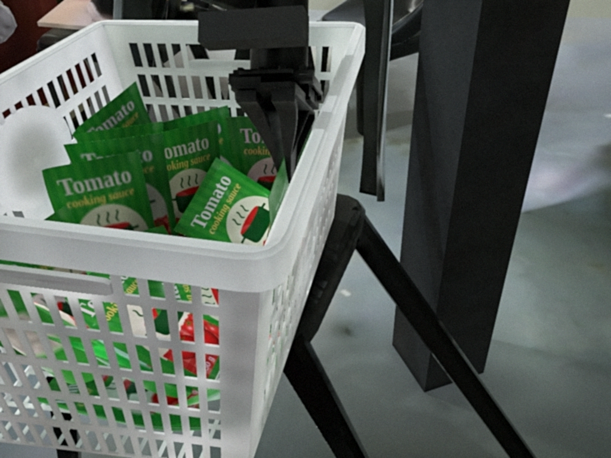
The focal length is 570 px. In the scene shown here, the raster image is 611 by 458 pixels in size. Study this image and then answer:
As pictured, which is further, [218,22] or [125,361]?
[125,361]

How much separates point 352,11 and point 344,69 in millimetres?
1789

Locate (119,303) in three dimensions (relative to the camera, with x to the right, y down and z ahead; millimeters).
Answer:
(-134, 54, 407)

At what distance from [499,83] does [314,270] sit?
36.6 centimetres

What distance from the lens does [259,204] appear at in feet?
2.429

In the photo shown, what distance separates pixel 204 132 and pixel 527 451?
69.1 centimetres

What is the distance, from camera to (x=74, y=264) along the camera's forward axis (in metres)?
0.371

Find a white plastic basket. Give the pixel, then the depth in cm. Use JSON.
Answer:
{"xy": [262, 268], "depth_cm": 34.8}

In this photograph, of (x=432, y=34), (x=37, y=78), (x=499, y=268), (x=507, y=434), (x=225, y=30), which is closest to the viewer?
(x=225, y=30)

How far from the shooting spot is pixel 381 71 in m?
0.851

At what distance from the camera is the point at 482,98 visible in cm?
78.9

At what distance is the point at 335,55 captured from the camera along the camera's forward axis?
72.0 centimetres

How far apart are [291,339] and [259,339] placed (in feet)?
0.826

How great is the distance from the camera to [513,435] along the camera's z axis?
2.904 feet

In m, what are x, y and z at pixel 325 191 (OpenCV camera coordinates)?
(0.024, -0.046, 0.683)

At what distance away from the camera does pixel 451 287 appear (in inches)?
38.93

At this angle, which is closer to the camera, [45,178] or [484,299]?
[45,178]

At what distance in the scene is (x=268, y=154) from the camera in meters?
0.776
